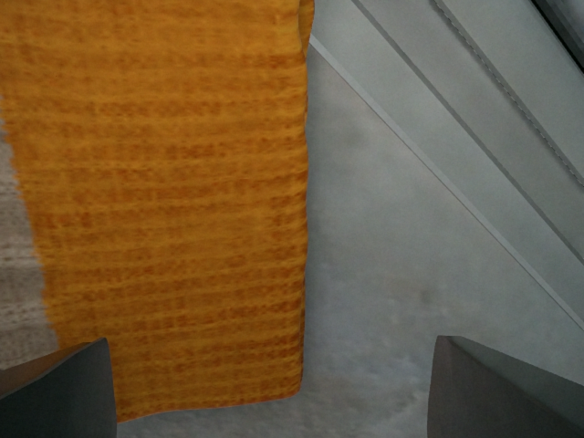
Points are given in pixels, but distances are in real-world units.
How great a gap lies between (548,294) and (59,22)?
3.58 inches

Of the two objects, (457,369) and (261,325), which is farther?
(261,325)

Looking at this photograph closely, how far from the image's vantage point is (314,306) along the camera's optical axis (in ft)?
0.387

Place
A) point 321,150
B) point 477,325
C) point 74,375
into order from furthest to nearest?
point 477,325, point 321,150, point 74,375

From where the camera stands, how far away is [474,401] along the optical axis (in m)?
0.067

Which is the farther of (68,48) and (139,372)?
(139,372)

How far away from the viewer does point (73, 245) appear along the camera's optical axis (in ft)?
0.319

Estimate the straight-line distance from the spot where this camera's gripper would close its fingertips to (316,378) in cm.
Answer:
4.1

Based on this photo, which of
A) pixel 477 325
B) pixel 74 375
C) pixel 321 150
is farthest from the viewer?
pixel 477 325

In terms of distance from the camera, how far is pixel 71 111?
0.087 meters

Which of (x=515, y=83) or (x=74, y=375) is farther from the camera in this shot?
(x=515, y=83)

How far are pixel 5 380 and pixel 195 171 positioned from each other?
0.038 m

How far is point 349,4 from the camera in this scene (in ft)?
0.335

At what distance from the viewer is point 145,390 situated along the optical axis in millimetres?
112

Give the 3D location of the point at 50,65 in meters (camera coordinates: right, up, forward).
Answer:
(-0.029, 0.018, 0.084)

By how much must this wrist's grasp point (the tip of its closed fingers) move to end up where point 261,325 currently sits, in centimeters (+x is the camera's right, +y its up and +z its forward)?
(-0.2, 0.4, 2.1)

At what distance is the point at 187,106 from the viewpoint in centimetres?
8.7

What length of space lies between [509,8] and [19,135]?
0.073 metres

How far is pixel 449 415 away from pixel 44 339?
0.063 m

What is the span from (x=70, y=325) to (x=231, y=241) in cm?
2.8

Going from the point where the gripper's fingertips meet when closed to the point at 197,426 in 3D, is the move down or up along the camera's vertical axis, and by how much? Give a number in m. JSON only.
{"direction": "down", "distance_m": 0.018}

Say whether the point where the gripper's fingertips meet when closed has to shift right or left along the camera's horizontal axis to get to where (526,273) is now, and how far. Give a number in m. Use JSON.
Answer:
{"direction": "right", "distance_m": 0.043}

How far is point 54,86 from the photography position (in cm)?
8.5

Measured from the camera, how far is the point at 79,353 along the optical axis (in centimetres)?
7.3

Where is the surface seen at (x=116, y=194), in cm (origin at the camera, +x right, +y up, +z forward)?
(-2.4, 0.3, 9.4)

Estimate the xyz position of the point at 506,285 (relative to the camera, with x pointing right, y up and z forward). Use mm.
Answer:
(37, -11, 120)

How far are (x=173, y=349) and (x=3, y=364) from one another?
0.087 feet
